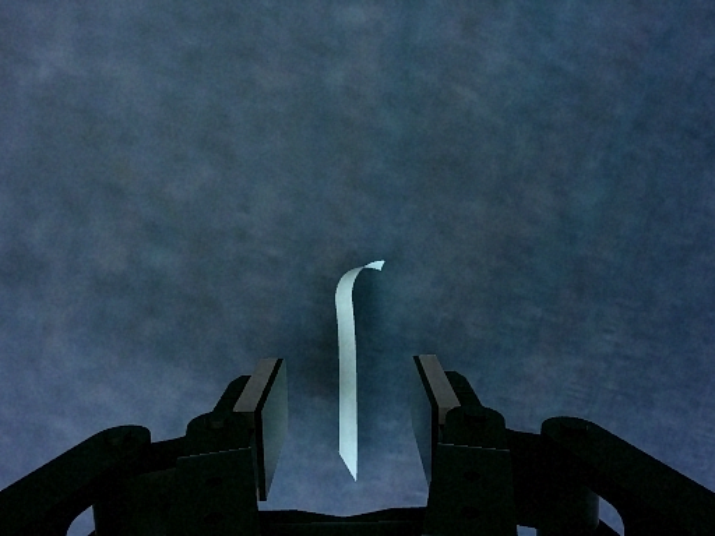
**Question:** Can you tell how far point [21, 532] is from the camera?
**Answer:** Estimated at 3 in.

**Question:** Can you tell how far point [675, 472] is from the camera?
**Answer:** Estimated at 4 in.

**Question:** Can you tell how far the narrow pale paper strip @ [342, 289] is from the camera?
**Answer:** Estimated at 7 in.

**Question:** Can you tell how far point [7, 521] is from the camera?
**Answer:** Estimated at 3 in.

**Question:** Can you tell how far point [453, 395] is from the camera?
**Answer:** Estimated at 5 in.

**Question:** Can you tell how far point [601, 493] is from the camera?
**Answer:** Estimated at 4 in.

